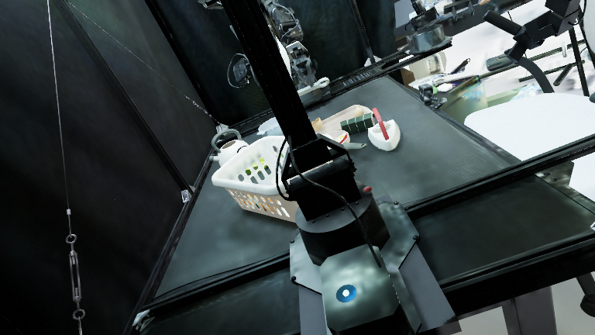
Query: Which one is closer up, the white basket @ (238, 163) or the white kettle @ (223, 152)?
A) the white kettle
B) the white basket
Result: B
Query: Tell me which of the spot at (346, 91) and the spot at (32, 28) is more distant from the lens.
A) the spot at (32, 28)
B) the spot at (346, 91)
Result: B
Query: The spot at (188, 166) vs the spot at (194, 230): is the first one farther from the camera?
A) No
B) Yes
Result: B
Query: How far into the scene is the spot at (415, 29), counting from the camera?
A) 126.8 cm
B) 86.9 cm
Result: A
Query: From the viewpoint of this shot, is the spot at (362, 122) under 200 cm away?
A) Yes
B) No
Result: A
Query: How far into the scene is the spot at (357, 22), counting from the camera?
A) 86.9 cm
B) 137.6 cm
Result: B
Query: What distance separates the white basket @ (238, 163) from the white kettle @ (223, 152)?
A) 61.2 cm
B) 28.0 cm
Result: B
